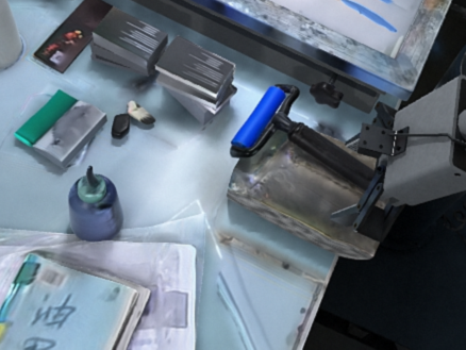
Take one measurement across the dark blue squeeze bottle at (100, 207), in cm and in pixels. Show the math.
Real span ≈ 6.0 cm
Edge pixels: (69, 212), (121, 205)
Apparent span = sqrt((121 - 69)^2 + (212 - 205)^2) = 52 px
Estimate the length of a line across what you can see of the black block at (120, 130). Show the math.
Real span ≈ 3.6 cm
Edge pixels: (119, 140), (122, 114)
Apparent span = sqrt((122 - 119)^2 + (140 - 114)^2) = 26 px
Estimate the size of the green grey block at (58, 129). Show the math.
Real span ≈ 9.0 cm
Edge pixels: (38, 152), (83, 102)
Apparent span = sqrt((83 - 38)^2 + (152 - 102)^2) = 67 px
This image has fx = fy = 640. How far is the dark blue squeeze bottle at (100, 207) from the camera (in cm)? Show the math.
Depth = focal length * real span / apparent span = 640 * 6.0 / 52 = 73.8 cm
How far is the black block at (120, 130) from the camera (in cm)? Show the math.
Depth = focal length * real span / apparent span = 640 * 3.6 / 26 = 88.6 cm
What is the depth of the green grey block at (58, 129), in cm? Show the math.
Depth = focal length * real span / apparent span = 640 * 9.0 / 67 = 86.0 cm
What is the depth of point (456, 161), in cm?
53.6
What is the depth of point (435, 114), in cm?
58.2
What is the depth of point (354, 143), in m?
0.72
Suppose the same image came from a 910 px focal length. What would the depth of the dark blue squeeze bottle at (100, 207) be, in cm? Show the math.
Depth = focal length * real span / apparent span = 910 * 6.0 / 52 = 105.0 cm
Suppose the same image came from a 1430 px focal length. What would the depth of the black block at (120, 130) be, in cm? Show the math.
Depth = focal length * real span / apparent span = 1430 * 3.6 / 26 = 198.0 cm
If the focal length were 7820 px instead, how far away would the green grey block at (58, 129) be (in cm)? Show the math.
Depth = focal length * real span / apparent span = 7820 * 9.0 / 67 = 1050.4 cm
